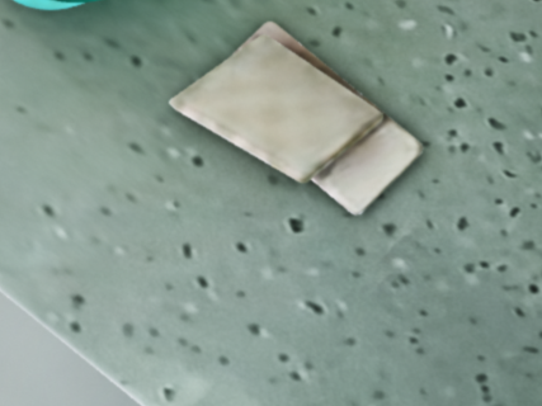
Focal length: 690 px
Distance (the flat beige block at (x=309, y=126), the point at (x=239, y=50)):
9 centimetres
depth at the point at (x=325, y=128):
52 centimetres
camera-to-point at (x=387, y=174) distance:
52 centimetres
